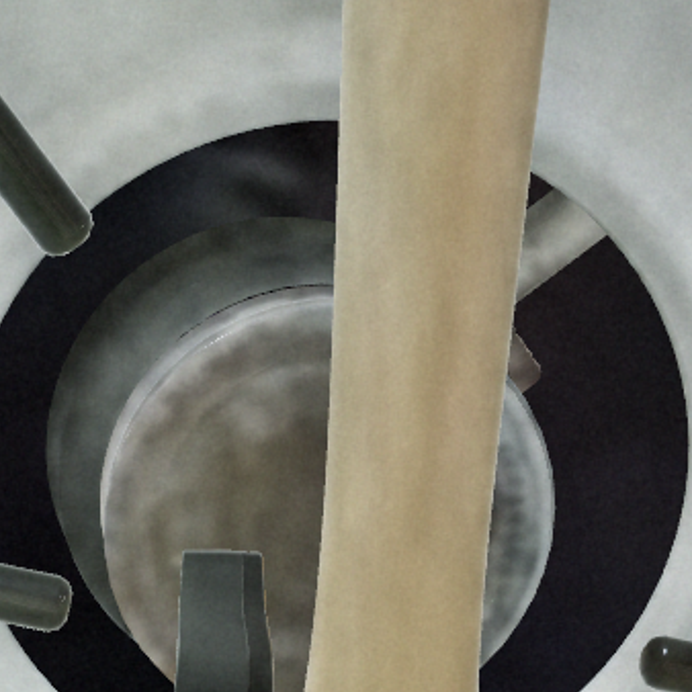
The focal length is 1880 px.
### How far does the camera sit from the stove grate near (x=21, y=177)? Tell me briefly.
The stove grate near (x=21, y=177) appears at a camera distance of 7.8 inches.

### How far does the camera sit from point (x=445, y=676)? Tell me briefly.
Point (x=445, y=676) appears at a camera distance of 8.0 inches.

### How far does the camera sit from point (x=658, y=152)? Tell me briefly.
Point (x=658, y=152) appears at a camera distance of 10.2 inches.

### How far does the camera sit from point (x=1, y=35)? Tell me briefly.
Point (x=1, y=35) appears at a camera distance of 9.7 inches.

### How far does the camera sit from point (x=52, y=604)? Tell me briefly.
Point (x=52, y=604) appears at a camera distance of 8.3 inches.

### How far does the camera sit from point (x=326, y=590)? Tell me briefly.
Point (x=326, y=590) appears at a camera distance of 7.9 inches.

